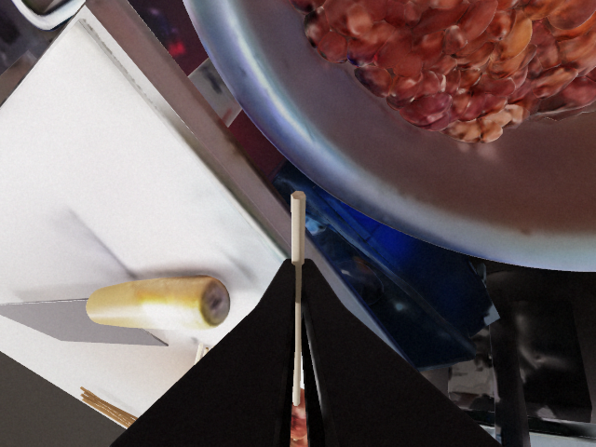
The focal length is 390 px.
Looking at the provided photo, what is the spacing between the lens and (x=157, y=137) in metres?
0.191

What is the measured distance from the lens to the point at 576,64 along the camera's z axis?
11.17 inches

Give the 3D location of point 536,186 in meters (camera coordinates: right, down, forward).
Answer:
(0.193, -0.030, 0.312)

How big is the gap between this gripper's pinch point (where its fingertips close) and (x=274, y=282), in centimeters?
2.5

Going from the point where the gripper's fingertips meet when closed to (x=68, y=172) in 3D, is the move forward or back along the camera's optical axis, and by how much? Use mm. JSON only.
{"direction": "forward", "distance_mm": 114}

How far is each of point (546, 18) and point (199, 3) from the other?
0.243m

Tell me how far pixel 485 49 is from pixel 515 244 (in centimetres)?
14.0

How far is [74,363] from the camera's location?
0.507m

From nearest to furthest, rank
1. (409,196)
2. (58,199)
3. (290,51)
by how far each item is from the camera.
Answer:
(58,199) → (290,51) → (409,196)

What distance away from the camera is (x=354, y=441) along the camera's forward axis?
0.045m

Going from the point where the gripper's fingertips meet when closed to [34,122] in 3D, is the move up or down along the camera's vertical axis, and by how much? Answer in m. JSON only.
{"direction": "up", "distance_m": 0.071}

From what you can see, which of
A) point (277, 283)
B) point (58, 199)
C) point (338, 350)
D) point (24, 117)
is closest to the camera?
point (338, 350)

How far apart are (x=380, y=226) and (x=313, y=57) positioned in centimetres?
38.6

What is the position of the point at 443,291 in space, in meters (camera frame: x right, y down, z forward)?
(0.268, 0.124, 0.713)

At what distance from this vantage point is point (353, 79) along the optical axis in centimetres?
32.7

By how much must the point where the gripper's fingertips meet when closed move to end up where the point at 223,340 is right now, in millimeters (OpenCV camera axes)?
(-13, 5, -51)

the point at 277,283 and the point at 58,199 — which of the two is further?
the point at 58,199

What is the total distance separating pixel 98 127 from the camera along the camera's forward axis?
0.199m

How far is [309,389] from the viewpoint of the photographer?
0.096 m

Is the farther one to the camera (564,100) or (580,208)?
(564,100)

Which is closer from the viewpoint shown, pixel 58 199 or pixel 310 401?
pixel 310 401

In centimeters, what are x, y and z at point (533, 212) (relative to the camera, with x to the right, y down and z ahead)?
(18.0, -0.8, 29.7)

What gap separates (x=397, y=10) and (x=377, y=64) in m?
0.039

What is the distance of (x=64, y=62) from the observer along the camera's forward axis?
0.177 m

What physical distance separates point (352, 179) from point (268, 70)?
96 mm

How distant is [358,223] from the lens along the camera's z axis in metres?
0.630

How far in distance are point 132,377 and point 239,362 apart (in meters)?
0.484
